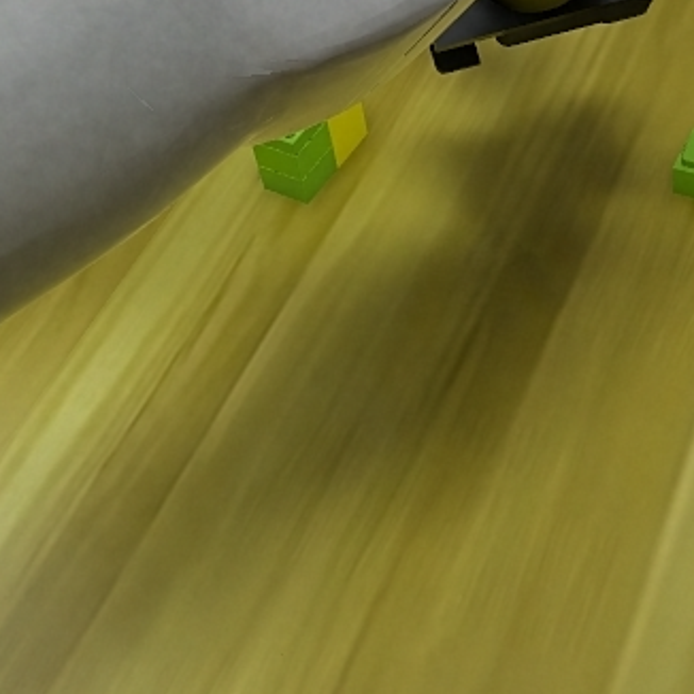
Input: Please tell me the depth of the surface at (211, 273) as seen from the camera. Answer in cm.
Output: 74.8
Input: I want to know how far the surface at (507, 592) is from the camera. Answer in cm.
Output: 60.3
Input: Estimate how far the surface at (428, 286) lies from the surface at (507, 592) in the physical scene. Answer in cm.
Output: 18.0
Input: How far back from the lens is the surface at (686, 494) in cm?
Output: 61.9
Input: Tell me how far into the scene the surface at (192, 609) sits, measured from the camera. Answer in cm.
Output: 62.2
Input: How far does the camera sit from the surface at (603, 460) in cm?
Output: 63.6
